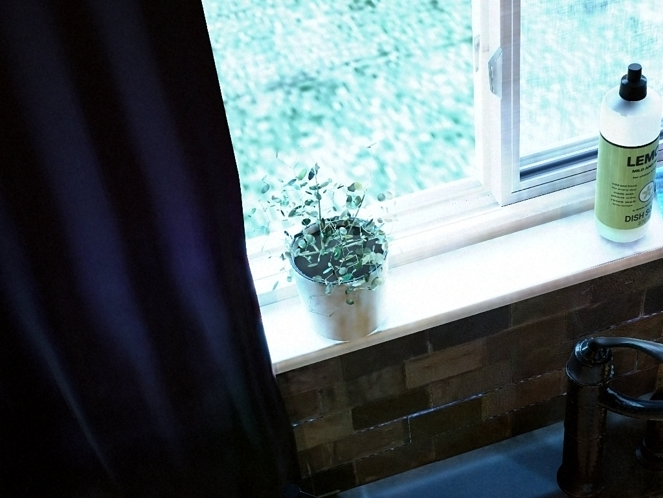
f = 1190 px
> Distance of the dark faucet spout near <609, 402> from the lens, in metres? Answer in JSON.
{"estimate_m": 1.28}
> distance from camera to the potted plant near <347, 295>, in metres? Answer in JSON.
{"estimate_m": 1.19}
> What depth does the camera see the black faucet near <593, 361> at, in metres? Answer in JSON.
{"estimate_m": 1.25}
